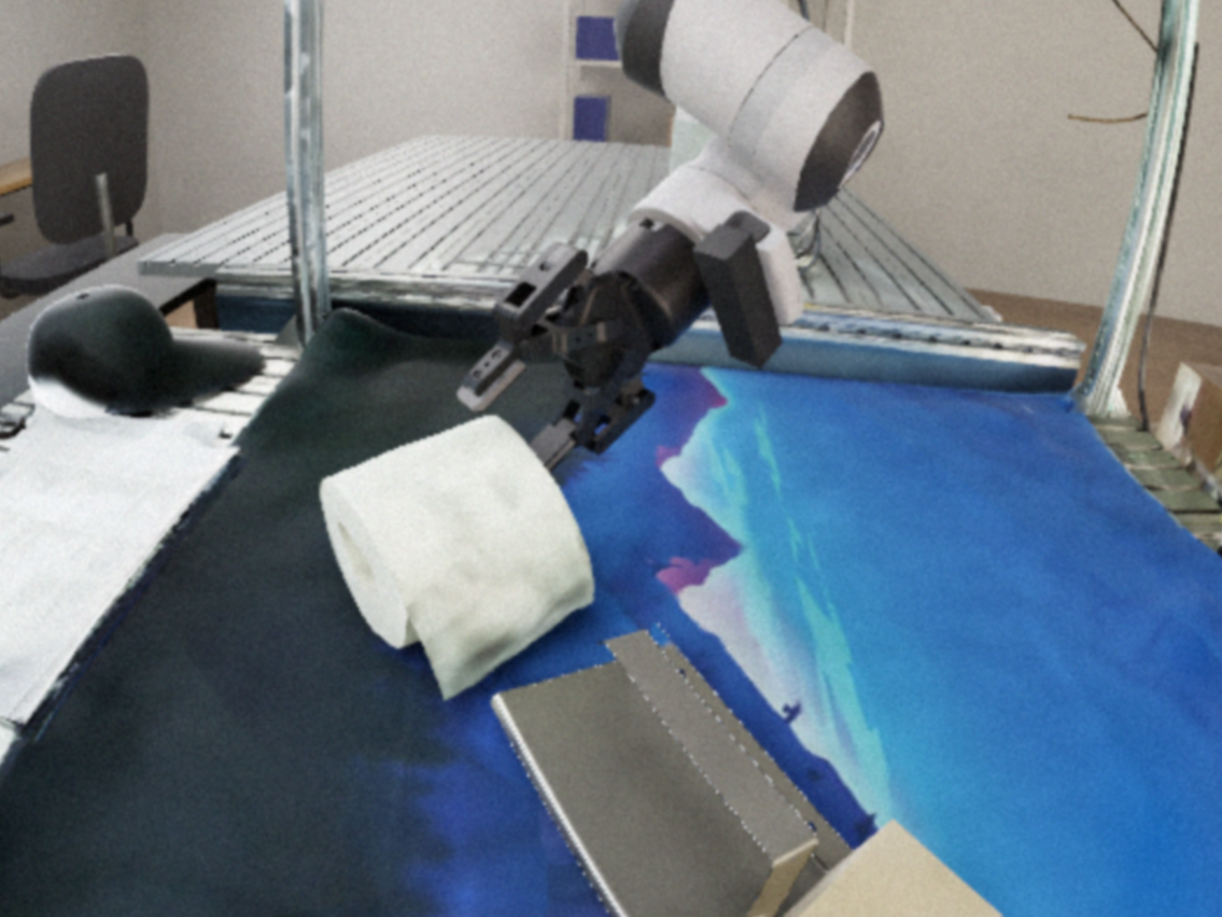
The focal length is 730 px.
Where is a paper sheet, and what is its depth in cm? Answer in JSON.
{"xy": [199, 437], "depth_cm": 56.1}
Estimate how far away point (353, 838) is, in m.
0.269
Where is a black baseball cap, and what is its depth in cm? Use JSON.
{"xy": [136, 358], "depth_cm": 59.6}
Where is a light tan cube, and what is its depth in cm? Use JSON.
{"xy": [899, 890], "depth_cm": 19.8}
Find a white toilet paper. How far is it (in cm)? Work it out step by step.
Location: (462, 528)
Edges: (408, 445), (513, 655)
Apparent size = √((513 − 408)² + (655 − 445)²) = 235 px
True size ≈ 12.9 cm
Distance from the camera = focal length × true size / apparent size = 730 × 12.9 / 235 = 40.1 cm
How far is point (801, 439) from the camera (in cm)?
61.6
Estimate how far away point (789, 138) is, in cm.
39.7
